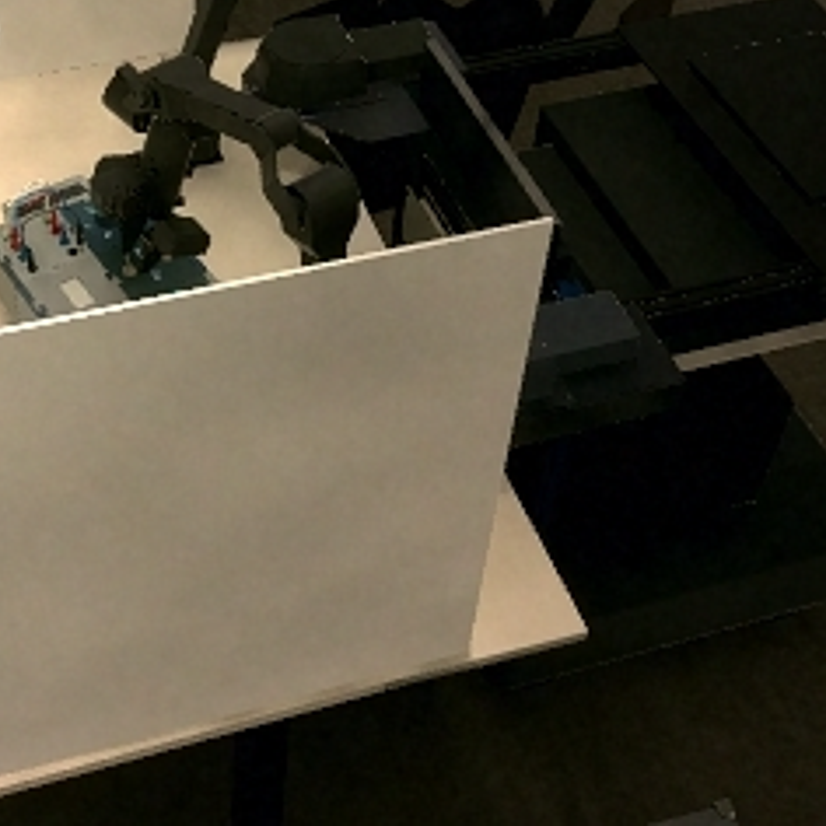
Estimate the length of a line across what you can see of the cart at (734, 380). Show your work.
Actual span ≈ 97.1 cm
Endpoints: (594, 35), (824, 601)
Span in the image = √((824 − 594)² + (601 − 35)²) = 611 px
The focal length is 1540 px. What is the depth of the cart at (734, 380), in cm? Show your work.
Depth = focal length × actual span / span in the image = 1540 × 97.1 / 611 = 244.7 cm
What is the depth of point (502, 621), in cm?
166.1
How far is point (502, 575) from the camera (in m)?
1.70
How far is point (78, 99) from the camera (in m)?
2.32
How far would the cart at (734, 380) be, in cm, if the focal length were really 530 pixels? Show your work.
Depth = focal length × actual span / span in the image = 530 × 97.1 / 611 = 84.2 cm
